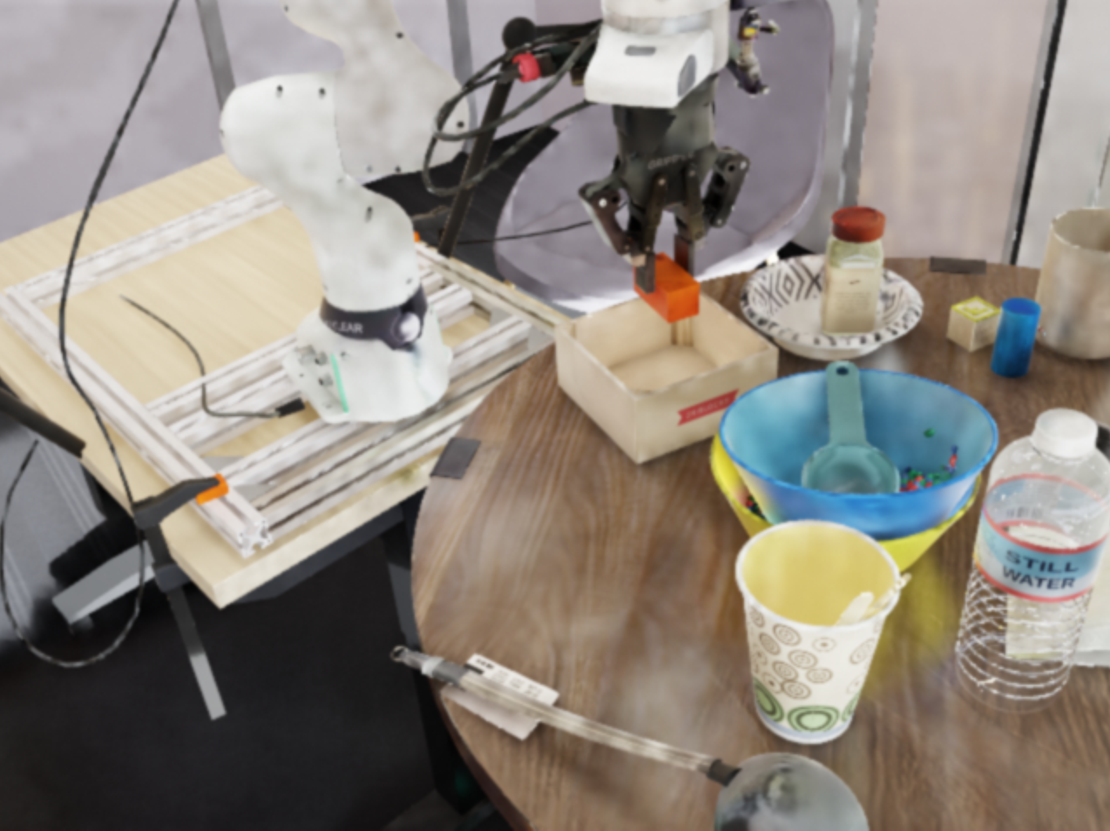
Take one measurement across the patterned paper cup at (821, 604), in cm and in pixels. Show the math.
Real size: about 12.8 cm
Edges: (809, 521), (842, 733)
Size in pixels = sqrt((842 - 809)^2 + (733 - 521)^2) = 215 px
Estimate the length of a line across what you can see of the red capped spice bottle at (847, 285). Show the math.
Real size: about 4.7 cm
Edges: (822, 283), (879, 289)
Size in pixels = sqrt((879 - 822)^2 + (289 - 283)^2) = 57 px
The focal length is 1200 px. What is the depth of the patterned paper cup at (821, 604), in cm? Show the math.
Depth = focal length * real size / size in pixels = 1200 * 12.8 / 215 = 71.4 cm
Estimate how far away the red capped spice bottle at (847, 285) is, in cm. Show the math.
Depth = focal length * real size / size in pixels = 1200 * 4.7 / 57 = 98.9 cm
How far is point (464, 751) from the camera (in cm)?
75.0
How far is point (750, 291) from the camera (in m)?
1.056
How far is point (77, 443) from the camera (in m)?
1.472
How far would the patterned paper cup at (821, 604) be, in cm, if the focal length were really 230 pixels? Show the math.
Depth = focal length * real size / size in pixels = 230 * 12.8 / 215 = 13.7 cm
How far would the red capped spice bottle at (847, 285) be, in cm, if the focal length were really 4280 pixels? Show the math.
Depth = focal length * real size / size in pixels = 4280 * 4.7 / 57 = 352.9 cm
